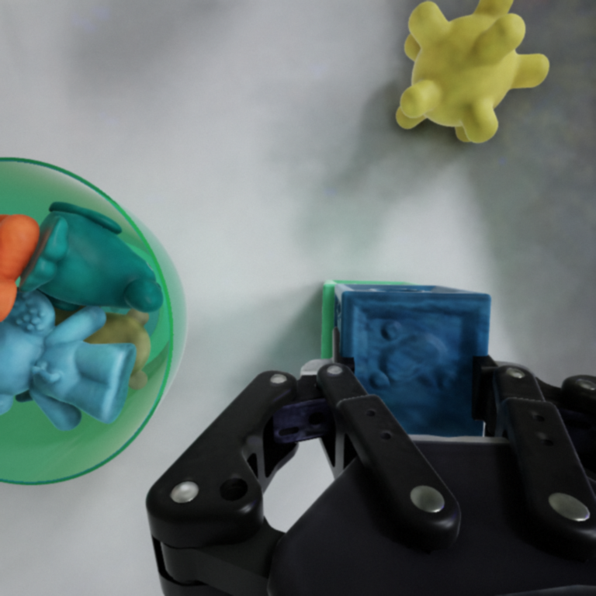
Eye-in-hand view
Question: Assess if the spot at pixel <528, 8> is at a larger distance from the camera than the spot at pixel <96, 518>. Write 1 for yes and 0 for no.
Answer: 0

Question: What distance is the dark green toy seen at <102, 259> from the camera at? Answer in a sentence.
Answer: The camera depth at the dark green toy seen at <102, 259> is 7.6 inches.

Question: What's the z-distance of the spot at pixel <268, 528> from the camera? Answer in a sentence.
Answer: Measured from the camera, the spot at pixel <268, 528> is 3.1 inches away.

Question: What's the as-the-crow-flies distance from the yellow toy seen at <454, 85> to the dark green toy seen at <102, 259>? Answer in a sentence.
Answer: The dark green toy seen at <102, 259> lies at a distance from the yellow toy seen at <454, 85> of about 7.6 inches.

